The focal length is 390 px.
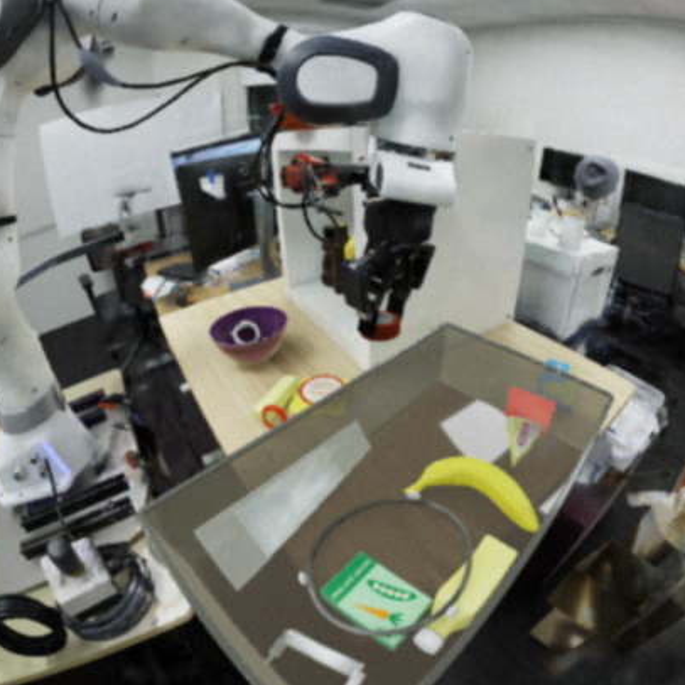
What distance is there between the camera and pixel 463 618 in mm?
282

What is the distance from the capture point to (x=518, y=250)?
0.740 metres

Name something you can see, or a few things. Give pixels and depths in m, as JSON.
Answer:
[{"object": "bracket", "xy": [297, 643], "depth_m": 0.293}, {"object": "flat whitish sheet", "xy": [252, 517], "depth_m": 0.400}, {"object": "yellow banana", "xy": [507, 500], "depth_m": 0.404}, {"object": "green vegetable box", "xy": [404, 604], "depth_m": 0.317}]

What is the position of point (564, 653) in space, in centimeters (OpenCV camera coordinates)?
(66.0, 94.0, 77.3)

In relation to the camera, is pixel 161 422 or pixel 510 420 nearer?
pixel 510 420

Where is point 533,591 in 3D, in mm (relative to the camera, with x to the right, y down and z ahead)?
(636, 834, 1011)

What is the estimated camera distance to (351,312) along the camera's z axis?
818 mm

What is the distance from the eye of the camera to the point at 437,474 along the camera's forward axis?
1.493 ft

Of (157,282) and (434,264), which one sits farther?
(157,282)

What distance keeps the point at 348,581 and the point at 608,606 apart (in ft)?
2.400

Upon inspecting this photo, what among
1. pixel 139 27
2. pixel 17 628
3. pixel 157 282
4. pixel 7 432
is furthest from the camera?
pixel 157 282

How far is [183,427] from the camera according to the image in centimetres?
183.5

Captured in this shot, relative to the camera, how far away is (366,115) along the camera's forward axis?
0.303m

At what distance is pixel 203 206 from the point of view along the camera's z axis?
108.9 centimetres

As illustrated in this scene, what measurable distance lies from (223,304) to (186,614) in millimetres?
759

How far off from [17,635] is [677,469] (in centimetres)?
229.3

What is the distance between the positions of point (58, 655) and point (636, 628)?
1310mm

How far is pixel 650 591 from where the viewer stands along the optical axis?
23.92 inches
